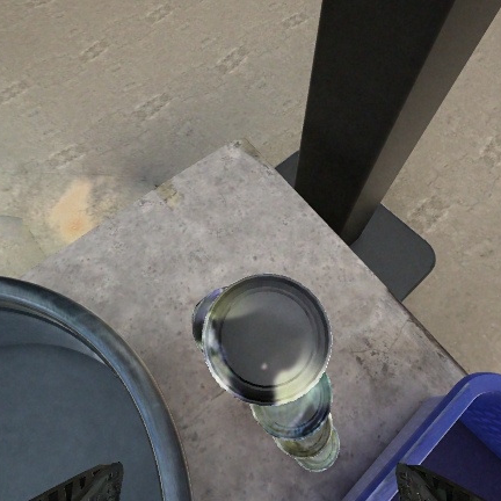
> What distance lies between point [267, 292] and the tips of the gripper, in centimeters?
Estimated at 6.0 centimeters.
> What distance lies between the small can at [248, 320] and the tips of the gripper, in centimeters?
Estimated at 5.1 centimeters.
> What distance lies between point [253, 377] and the tips of the gripper, in centimeters?
Estimated at 3.6 centimeters.
